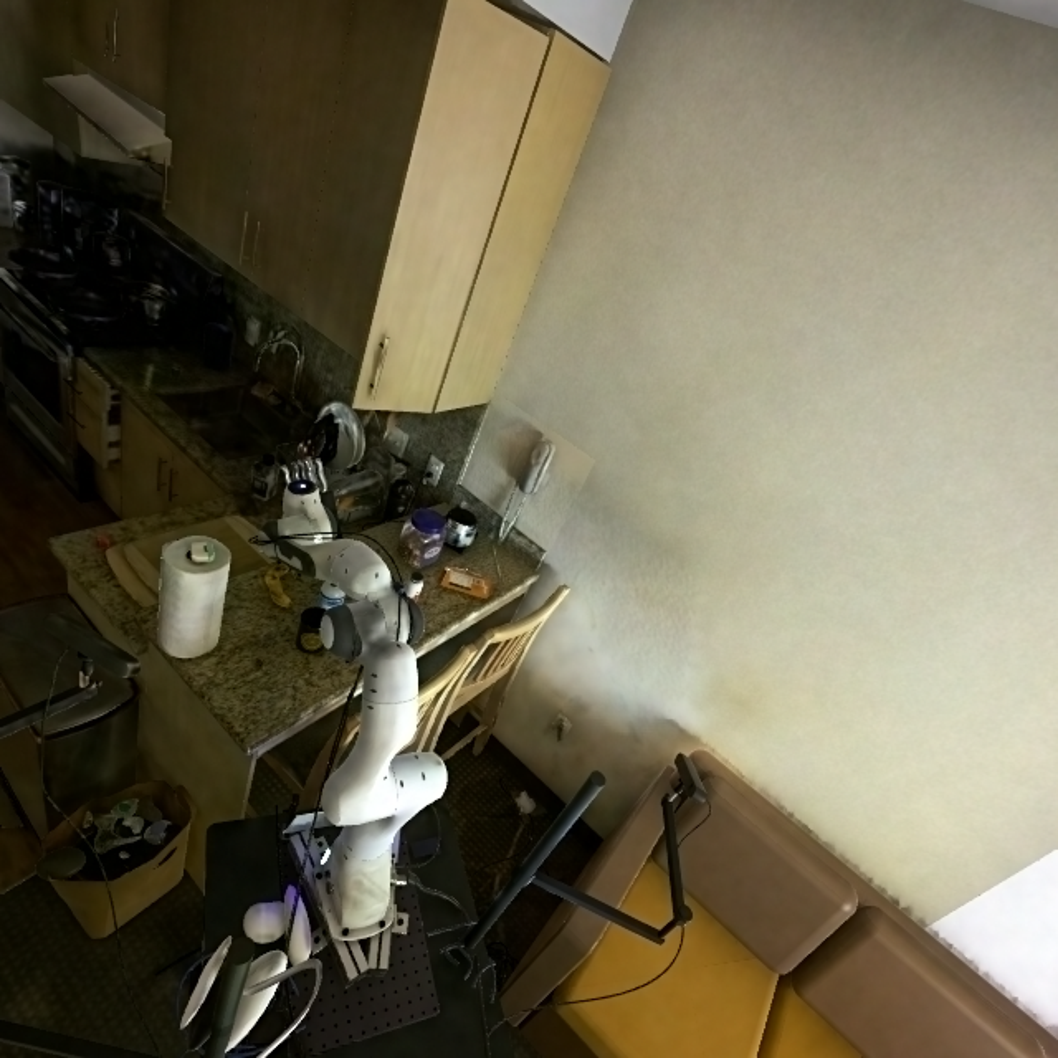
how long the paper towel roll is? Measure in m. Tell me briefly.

close to 0.31 meters

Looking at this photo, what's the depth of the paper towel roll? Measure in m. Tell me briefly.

Looks like 1.35 meters.

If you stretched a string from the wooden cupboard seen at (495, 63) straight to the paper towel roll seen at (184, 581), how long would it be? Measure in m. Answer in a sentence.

They're about 1.39 meters apart.

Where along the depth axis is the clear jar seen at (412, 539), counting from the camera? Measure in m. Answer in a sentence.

The depth is 2.02 meters.

